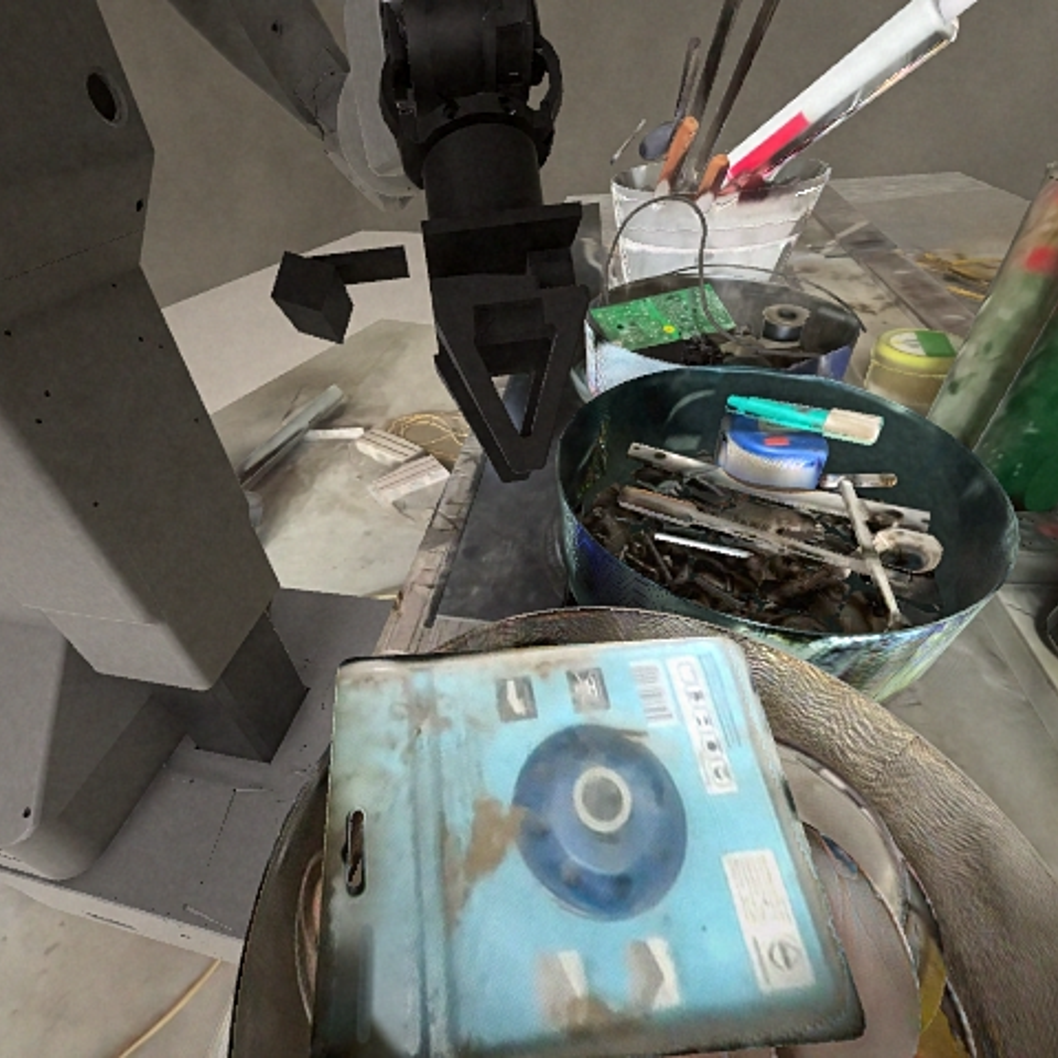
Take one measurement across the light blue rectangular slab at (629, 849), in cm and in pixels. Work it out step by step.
Actual size ≈ 20.4 cm
Endpoints: (321, 867), (806, 839)
Size in the image = √((806 - 321)² + (867 - 839)²) = 486 px
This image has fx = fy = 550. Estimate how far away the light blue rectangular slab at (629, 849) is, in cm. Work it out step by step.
Distance from the camera = focal length × actual size / size in the image = 550 × 20.4 / 486 = 23.1 cm
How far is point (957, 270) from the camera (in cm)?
82.2
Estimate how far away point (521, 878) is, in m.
0.226
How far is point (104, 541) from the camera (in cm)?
45.7
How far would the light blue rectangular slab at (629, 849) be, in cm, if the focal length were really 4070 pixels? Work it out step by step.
Distance from the camera = focal length × actual size / size in the image = 4070 × 20.4 / 486 = 170.8 cm
